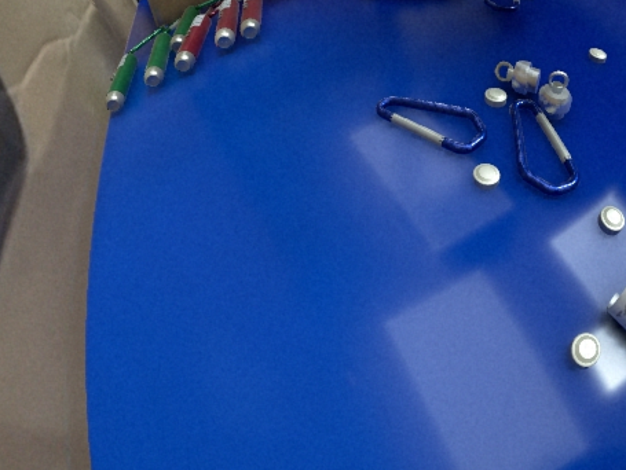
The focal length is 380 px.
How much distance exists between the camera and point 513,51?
0.465 ft

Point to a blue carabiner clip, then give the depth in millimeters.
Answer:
(574, 180), 98 millimeters

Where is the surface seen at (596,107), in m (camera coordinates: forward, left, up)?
(0.114, -0.114, 0.046)

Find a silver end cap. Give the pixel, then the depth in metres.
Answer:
[523,80], 0.118 metres

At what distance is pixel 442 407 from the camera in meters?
0.08

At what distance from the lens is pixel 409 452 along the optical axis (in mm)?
78

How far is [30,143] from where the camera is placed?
0.435ft

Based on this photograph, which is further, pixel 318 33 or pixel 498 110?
pixel 318 33

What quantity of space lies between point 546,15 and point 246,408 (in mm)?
226

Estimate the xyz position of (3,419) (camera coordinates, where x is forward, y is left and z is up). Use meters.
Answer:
(0.078, 0.093, -0.061)

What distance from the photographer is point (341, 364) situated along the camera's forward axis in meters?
0.09

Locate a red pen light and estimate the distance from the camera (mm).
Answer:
(186, 63), 197 mm

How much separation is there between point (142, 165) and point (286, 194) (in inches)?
3.22

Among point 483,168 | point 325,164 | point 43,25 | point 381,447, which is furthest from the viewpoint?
point 43,25

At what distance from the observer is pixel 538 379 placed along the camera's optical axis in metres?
0.08

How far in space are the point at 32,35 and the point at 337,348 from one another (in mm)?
218

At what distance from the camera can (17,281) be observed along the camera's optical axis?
10.6 cm

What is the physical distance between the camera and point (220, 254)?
0.404 ft

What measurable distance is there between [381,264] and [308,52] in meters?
0.13

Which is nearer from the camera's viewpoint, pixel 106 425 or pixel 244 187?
pixel 106 425
